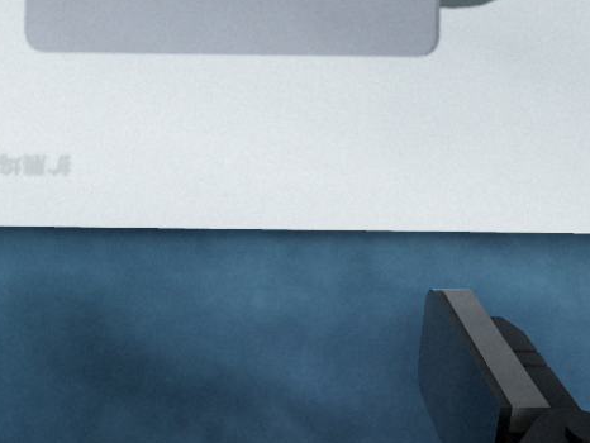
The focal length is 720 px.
1. I'd like the distance from the camera to the surface at x=353, y=39.
about 6.3 inches
2. From where this photo was taken, how far away is the surface at x=151, y=246?
about 6.8 inches
3. What distance separates the surface at x=476, y=371 from the camera?
about 4.3 inches
